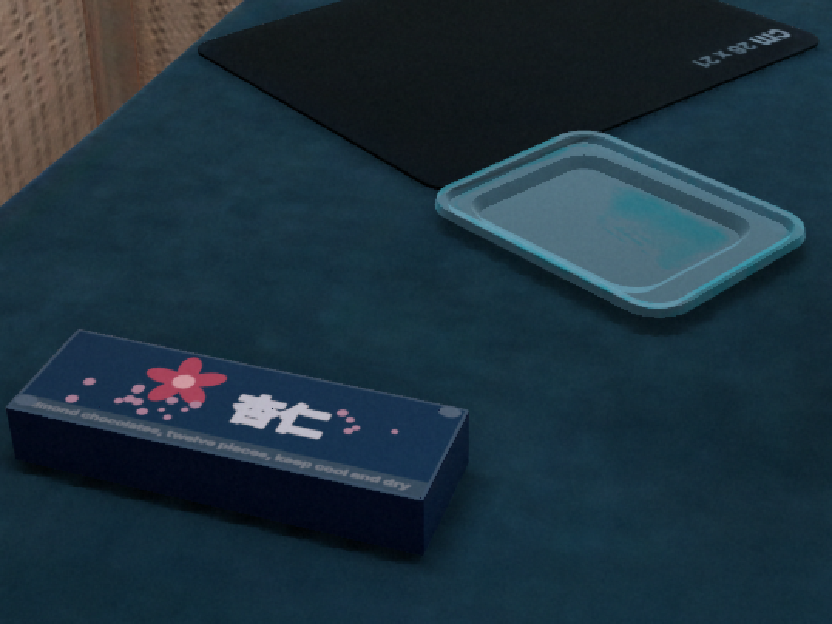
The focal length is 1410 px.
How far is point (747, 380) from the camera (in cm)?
55.7
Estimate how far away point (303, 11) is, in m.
0.918
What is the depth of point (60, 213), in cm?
69.6
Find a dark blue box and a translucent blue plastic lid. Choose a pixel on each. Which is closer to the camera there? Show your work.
Dark blue box: at (328, 479), depth ≈ 47.6 cm
Translucent blue plastic lid: at (655, 243), depth ≈ 64.6 cm
Compare the depths: 47.6 < 64.6
Closer: dark blue box
